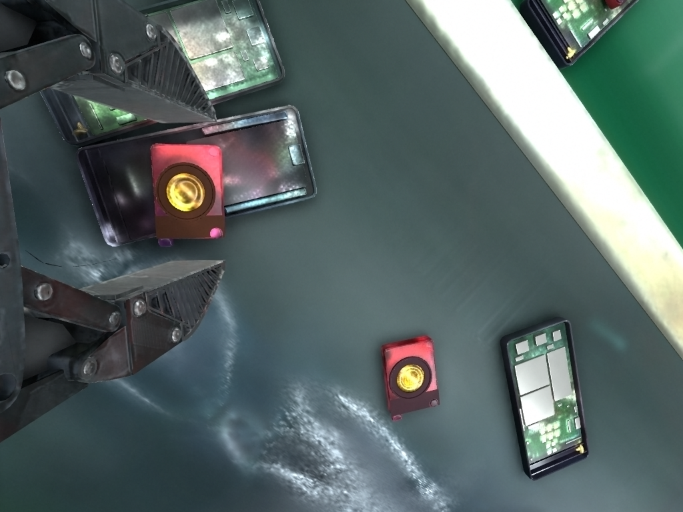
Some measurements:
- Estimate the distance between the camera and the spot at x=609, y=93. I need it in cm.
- 26.9 centimetres
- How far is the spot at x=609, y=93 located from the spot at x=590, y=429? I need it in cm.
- 24.2 centimetres
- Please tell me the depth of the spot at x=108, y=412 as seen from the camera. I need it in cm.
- 22.2 centimetres
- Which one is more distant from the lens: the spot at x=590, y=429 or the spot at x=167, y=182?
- The spot at x=590, y=429
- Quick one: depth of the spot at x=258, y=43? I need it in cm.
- 20.3 centimetres
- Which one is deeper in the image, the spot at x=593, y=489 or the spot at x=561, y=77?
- The spot at x=593, y=489
